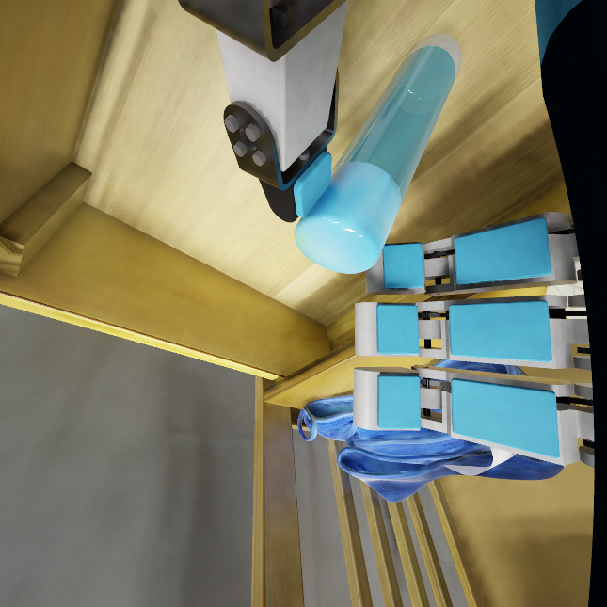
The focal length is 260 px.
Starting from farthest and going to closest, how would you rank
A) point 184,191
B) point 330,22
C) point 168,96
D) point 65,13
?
point 184,191
point 168,96
point 65,13
point 330,22

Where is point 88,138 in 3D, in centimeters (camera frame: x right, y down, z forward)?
(-15.2, -11.6, 17.7)

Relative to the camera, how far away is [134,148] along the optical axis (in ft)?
0.605

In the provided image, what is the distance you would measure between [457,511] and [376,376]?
448 mm

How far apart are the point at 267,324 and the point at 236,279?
0.063 metres

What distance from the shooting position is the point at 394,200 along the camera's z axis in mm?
111

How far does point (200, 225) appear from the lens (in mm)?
238

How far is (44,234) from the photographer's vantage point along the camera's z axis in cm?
16.0

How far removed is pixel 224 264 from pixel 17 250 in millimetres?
157

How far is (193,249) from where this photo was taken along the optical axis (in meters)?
0.257

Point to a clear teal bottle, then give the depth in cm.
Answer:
(423, 89), 12.6 cm

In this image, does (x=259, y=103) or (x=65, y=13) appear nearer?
(x=259, y=103)

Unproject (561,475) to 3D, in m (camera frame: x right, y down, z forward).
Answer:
(0.327, 0.219, 0.344)

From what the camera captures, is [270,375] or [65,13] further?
[270,375]

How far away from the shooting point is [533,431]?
94 mm

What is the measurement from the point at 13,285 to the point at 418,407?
0.755ft

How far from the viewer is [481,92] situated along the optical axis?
0.605 feet

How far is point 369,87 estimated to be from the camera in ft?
0.573
